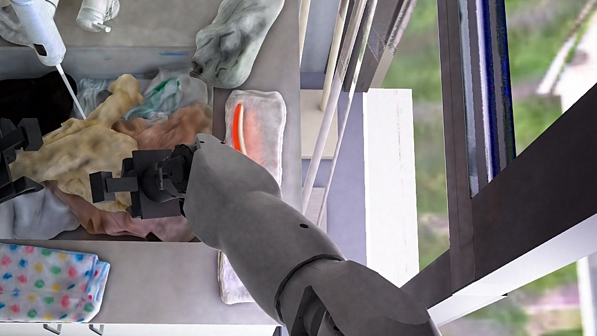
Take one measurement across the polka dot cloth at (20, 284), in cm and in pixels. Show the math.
Actual span ≈ 11.2 cm
Edges: (17, 321), (25, 245)
Apparent span = √((25 - 17)² + (321 - 245)²) = 76 px
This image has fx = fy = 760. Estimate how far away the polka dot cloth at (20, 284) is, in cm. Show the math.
Distance from the camera = focal length × actual span / apparent span = 760 × 11.2 / 76 = 112.0 cm
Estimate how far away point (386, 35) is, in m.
1.69
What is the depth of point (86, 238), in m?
1.31
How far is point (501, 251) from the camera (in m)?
0.77
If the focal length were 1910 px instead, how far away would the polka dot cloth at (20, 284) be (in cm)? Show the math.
Distance from the camera = focal length × actual span / apparent span = 1910 × 11.2 / 76 = 281.5 cm
